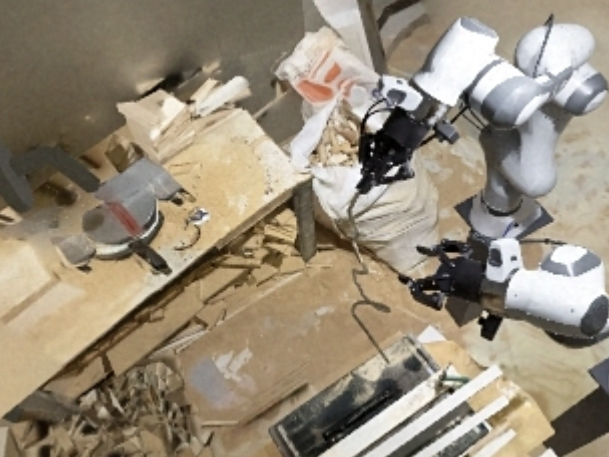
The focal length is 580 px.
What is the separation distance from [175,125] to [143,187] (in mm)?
262

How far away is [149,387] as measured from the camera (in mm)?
2516

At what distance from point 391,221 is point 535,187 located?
1.059 m

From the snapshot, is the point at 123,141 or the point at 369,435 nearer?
the point at 369,435

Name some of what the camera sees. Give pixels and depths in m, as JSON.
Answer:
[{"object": "long white strip", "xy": [459, 399], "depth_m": 1.628}, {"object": "long white board", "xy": [417, 395], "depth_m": 1.649}]

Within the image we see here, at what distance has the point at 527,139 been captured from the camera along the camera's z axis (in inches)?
59.08

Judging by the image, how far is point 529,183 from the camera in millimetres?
1544

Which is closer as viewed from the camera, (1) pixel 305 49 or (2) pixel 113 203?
(2) pixel 113 203

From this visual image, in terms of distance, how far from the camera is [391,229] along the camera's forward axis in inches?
102.33

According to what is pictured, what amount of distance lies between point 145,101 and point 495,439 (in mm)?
1644

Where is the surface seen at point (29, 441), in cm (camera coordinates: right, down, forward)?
(-103.8, 79.7, 219.7)

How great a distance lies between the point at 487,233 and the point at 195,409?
1450 mm

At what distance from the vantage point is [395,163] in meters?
1.053

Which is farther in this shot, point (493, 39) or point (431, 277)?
point (431, 277)

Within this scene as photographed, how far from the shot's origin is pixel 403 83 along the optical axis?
100.6 cm

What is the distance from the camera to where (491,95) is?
3.239 feet

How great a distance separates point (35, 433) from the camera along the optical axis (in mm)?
2209

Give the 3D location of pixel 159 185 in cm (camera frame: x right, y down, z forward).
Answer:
(-54.0, -16.3, 213.5)
